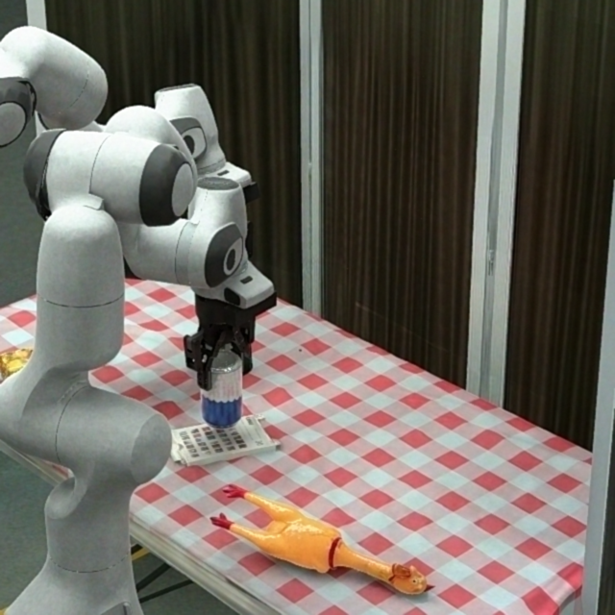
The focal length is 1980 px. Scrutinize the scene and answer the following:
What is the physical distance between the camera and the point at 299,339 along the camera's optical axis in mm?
3412

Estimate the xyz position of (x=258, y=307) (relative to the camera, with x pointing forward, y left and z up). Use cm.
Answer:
(296.3, 7.4, -0.1)

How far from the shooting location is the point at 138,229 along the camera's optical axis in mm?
2848

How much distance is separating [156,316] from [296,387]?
34.5 centimetres

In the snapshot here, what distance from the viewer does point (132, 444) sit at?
2.476m

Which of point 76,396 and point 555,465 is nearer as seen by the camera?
point 76,396

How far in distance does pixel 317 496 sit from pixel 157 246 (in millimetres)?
466

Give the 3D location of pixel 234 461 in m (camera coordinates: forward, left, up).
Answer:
(3.089, 0.113, -0.241)

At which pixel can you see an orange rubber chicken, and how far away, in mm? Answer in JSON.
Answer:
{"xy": [328, 548], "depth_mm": 2815}

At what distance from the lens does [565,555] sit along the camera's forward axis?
9.437 ft

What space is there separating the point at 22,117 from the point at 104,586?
0.656 meters

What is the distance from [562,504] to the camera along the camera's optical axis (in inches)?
117.59

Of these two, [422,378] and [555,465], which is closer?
[555,465]

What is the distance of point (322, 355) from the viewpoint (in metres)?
3.374

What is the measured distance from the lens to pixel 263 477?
3.051 metres

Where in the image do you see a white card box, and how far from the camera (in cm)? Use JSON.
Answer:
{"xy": [213, 445], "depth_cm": 311.1}

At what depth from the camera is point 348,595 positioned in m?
2.793

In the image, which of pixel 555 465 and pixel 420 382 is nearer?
pixel 555 465

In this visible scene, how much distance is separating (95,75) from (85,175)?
17.72 inches
